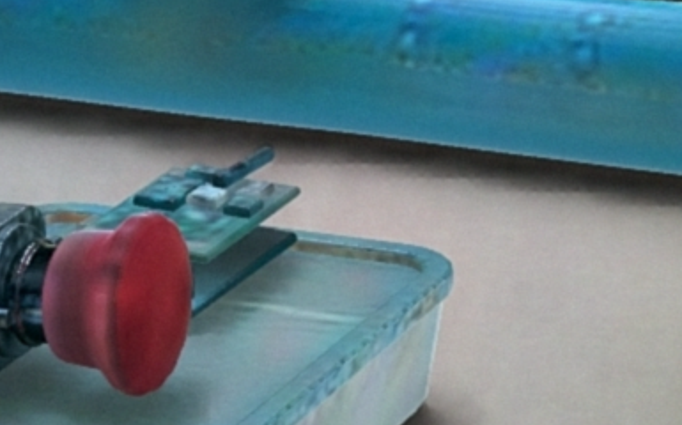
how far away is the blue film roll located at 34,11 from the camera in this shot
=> 45.5 in
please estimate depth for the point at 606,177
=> 43.9 in
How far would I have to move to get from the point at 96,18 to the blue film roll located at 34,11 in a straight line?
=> 0.8 in
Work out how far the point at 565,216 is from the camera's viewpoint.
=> 42.8 in
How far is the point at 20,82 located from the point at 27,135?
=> 0.9 in
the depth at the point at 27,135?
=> 45.4 in
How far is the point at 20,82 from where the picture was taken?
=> 46.1 in
